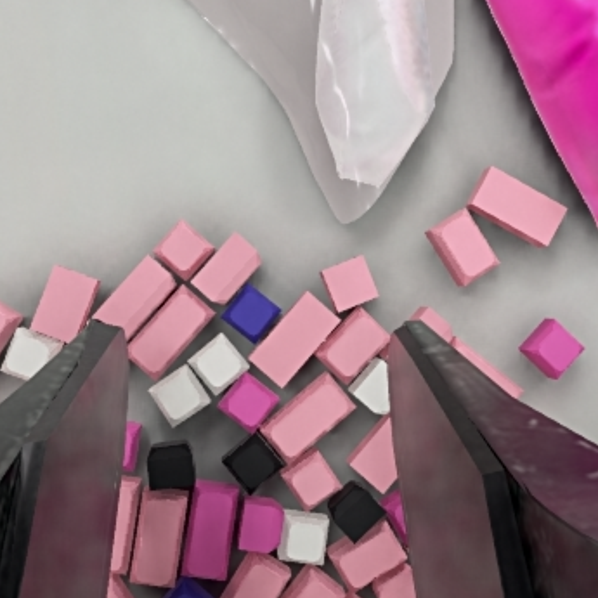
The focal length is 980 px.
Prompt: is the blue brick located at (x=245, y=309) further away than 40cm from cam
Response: no

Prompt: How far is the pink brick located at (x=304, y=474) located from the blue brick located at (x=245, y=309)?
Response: 3.2cm

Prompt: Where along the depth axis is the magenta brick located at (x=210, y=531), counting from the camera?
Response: 17.8cm

